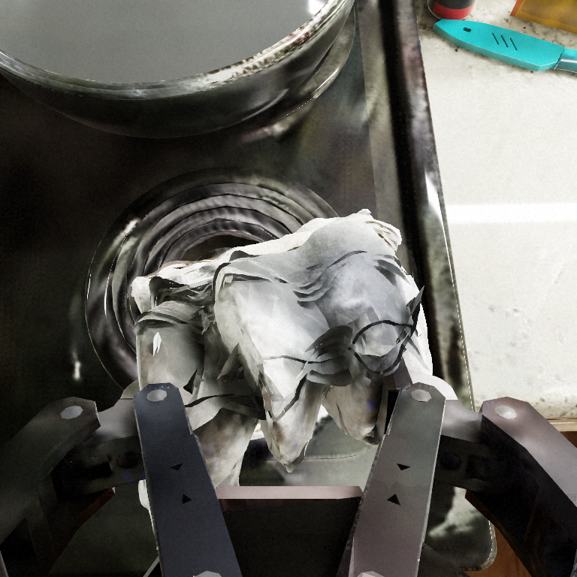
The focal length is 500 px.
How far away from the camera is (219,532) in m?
0.085

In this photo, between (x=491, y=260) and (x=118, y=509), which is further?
(x=491, y=260)

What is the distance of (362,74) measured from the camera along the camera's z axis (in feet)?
1.222

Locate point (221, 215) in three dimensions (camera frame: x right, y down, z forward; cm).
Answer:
(-4.4, -4.7, 32.5)

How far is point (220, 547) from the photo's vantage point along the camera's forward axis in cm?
8.2

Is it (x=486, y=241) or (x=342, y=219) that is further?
(x=486, y=241)

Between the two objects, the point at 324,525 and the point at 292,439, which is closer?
the point at 324,525

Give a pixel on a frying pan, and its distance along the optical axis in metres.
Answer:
[164,121], 0.293 metres

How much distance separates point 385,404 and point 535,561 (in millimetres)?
48

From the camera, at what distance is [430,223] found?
0.318 meters

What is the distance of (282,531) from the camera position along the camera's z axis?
9.3 cm

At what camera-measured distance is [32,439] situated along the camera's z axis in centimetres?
11.1

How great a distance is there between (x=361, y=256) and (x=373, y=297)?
0.052 feet

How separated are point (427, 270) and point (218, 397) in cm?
20.6

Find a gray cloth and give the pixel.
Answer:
[326, 327]

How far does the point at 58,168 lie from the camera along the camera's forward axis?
0.346m

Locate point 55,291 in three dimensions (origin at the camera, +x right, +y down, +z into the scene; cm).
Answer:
(-14.6, 0.2, 31.4)

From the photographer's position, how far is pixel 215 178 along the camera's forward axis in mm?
337

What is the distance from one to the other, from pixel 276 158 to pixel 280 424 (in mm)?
251
